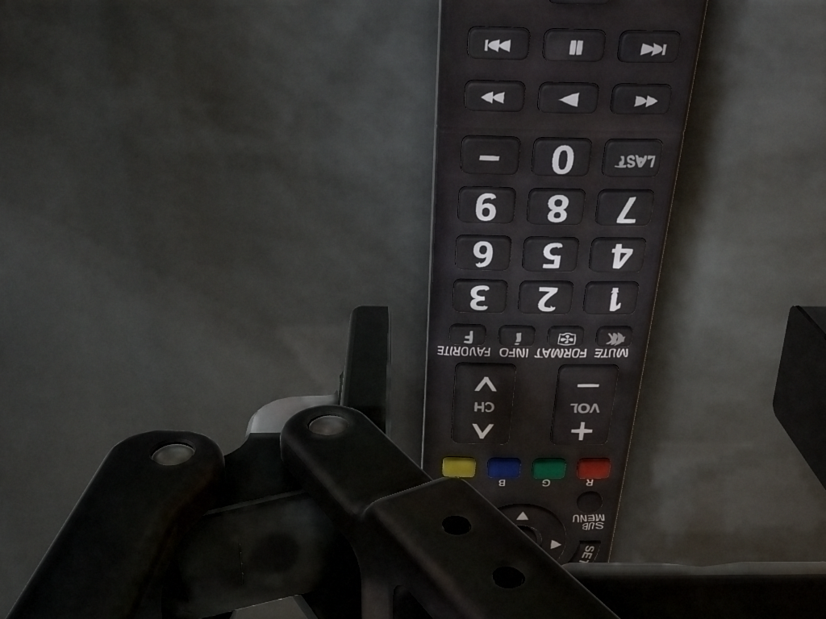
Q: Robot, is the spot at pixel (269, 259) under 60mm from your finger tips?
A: no
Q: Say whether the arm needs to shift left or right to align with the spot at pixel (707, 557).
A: right
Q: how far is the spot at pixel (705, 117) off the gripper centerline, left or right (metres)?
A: right: 0.035
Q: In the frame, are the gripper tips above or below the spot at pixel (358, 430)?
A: above
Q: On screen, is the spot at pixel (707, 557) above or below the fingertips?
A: below
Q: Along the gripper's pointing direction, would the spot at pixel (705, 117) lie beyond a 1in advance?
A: yes
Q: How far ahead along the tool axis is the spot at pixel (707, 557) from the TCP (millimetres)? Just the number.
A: 66
